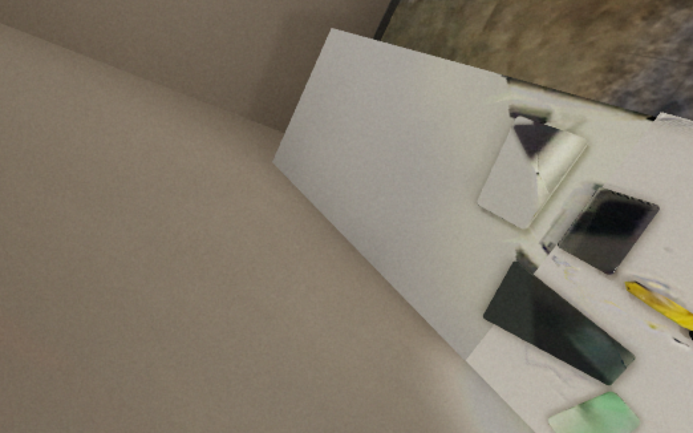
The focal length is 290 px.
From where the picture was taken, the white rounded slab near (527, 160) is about 0.569 m away.
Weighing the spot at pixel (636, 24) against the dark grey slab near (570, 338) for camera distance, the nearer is the dark grey slab near (570, 338).
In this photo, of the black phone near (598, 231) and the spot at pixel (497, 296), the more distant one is the spot at pixel (497, 296).
